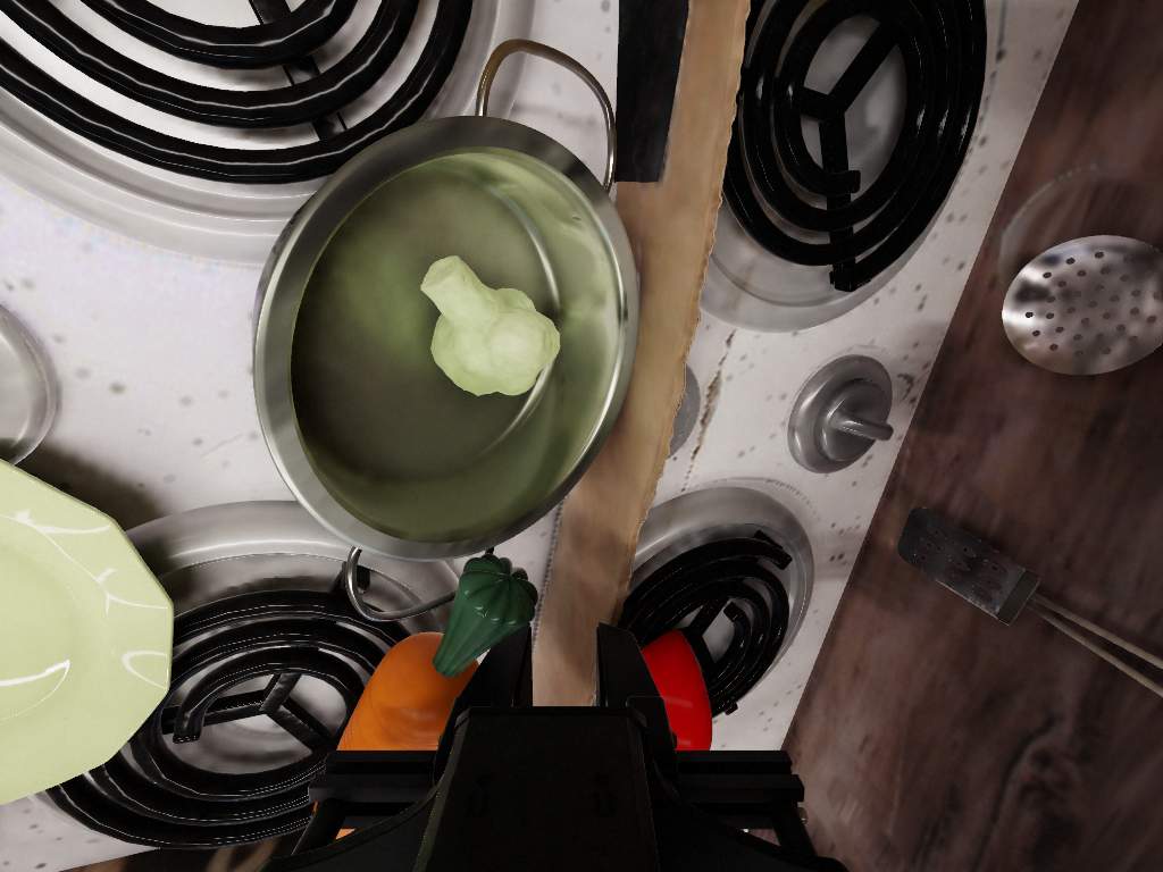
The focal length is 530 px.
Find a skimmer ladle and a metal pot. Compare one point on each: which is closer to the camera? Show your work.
Skimmer ladle: pixel (1088, 305), depth ≈ 17.5 cm
Metal pot: pixel (407, 455), depth ≈ 14.0 cm
Depths: 14.0 < 17.5
Answer: metal pot
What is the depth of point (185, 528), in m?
0.138
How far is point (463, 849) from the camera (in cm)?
6.2
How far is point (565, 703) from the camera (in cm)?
18.3
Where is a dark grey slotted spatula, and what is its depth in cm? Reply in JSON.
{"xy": [1013, 597], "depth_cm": 18.8}
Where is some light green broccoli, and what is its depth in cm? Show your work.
Position in the image: (471, 334)
Edge pixels: (454, 383), (505, 288)
Size in pixels = √((505 - 454)² + (383 - 288)²) = 108 px
True size ≈ 2.6 cm
Depth = focal length × true size / size in pixels = 530 × 2.6 / 108 = 12.8 cm
